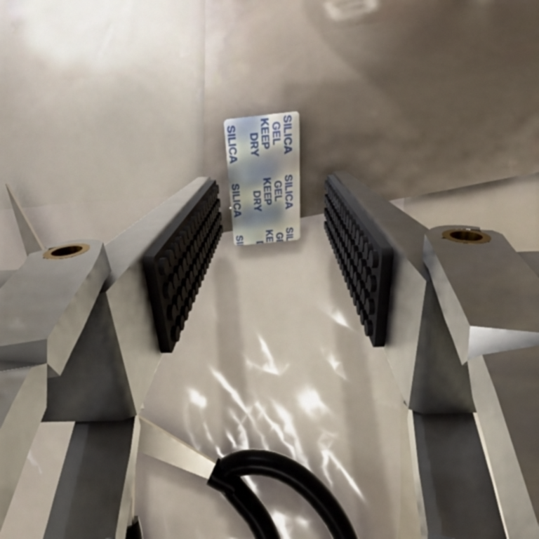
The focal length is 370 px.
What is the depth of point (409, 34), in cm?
12.7
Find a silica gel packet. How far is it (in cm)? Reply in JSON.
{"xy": [260, 196], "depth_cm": 13.4}
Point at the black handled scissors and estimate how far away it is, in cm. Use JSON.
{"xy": [267, 462], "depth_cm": 12.9}
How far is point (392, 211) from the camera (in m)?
0.08
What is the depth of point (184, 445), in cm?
13.5
